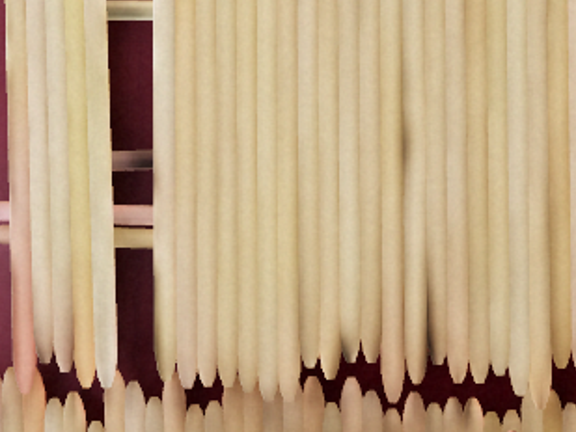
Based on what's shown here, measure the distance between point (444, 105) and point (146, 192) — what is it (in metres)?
0.029

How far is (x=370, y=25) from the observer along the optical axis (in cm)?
11.7

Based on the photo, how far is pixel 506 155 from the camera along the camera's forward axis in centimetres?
11.8

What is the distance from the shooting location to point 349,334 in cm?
11.9

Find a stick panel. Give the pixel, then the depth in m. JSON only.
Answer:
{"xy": [340, 64], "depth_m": 0.118}

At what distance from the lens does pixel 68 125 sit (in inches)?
4.71

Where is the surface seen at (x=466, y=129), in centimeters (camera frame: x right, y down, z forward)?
(1.6, -0.8, 11.8)

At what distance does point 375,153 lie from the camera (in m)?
0.118

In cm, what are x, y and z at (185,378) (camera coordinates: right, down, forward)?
(-0.9, 1.5, 12.0)

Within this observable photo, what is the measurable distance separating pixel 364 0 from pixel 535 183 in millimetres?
23

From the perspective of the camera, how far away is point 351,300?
0.390 feet

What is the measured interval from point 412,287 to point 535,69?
23 millimetres

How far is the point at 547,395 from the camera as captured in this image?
11.9 cm

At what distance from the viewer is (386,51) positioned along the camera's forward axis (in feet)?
0.385

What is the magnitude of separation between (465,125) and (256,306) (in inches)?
0.98
